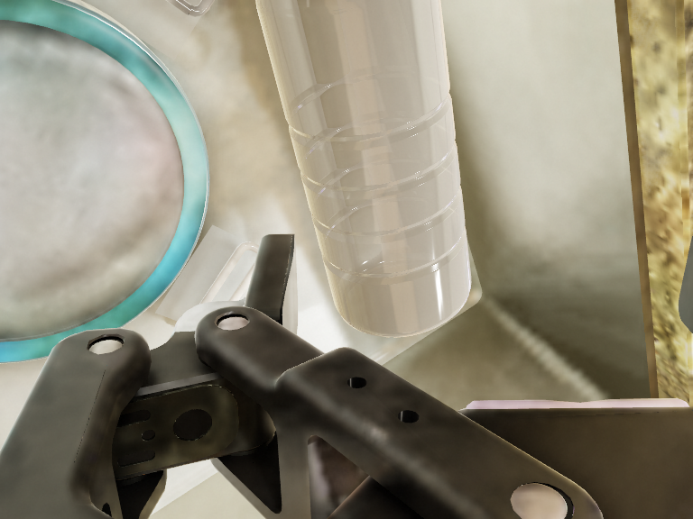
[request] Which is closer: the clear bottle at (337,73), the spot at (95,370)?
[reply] spot at (95,370)
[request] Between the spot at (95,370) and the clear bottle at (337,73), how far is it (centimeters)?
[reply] 17.4
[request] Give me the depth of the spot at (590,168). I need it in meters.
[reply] 0.242
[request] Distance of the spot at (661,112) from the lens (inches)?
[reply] 7.9
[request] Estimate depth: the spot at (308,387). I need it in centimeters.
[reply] 8.6
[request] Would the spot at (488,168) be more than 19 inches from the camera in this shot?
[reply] No.
